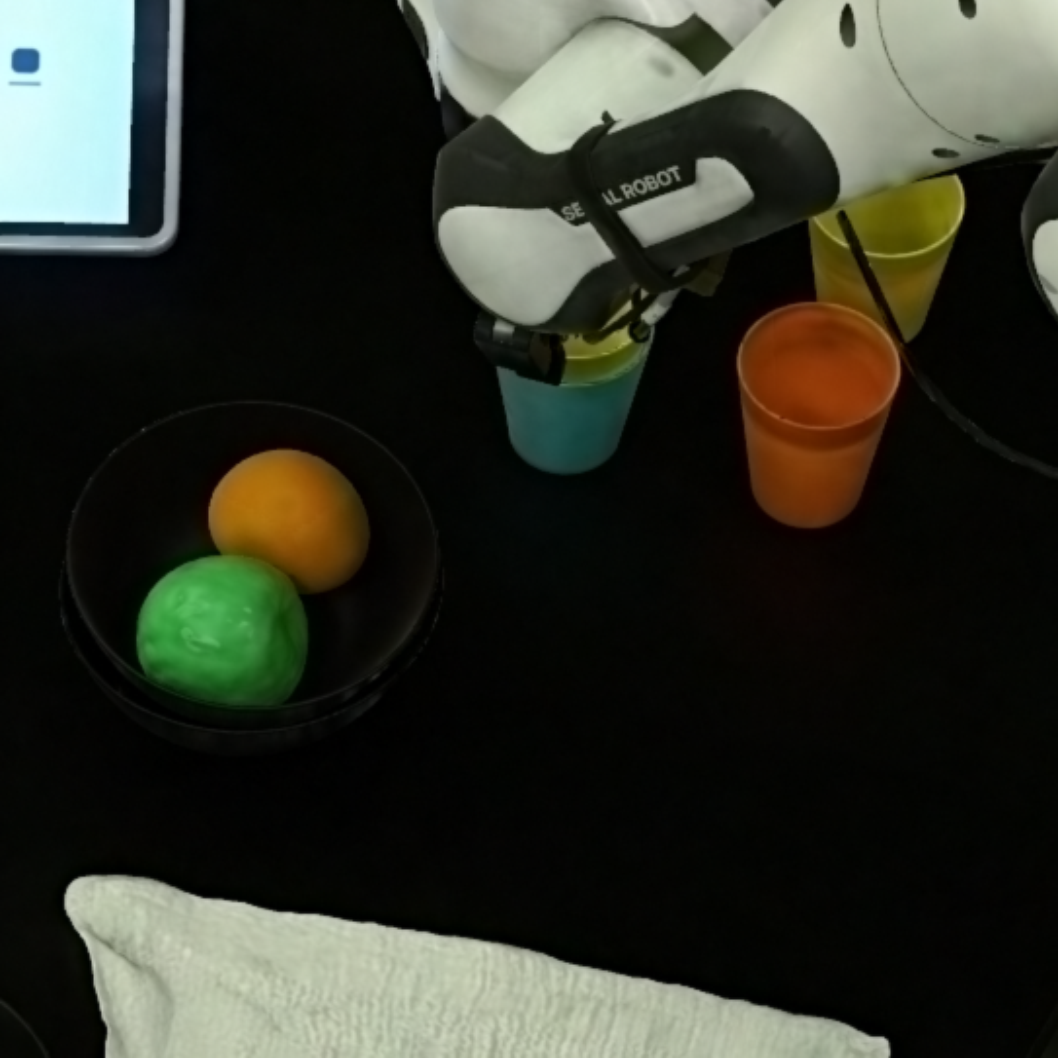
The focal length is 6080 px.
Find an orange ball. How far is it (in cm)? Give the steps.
Position in the image: (320, 509)
Opposite edges: (222, 481), (365, 554)
Apparent span = √((365 - 222)² + (554 - 481)²) = 161 px
True span ≈ 7.5 cm
Distance from the camera = focal length · true span / apparent span = 6080 · 7.5 / 161 = 283.2 cm
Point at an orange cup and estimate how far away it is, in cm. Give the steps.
Position in the image: (831, 386)
Opposite edges: (818, 302), (818, 527)
Apparent span = 527 - 302 = 225 px
True span ≈ 11.0 cm
Distance from the camera = focal length · true span / apparent span = 6080 · 11.0 / 225 = 297.2 cm
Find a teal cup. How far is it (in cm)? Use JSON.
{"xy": [564, 441], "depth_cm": 291.5}
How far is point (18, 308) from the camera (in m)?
2.987
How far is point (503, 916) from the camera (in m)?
2.774
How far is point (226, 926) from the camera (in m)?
2.756
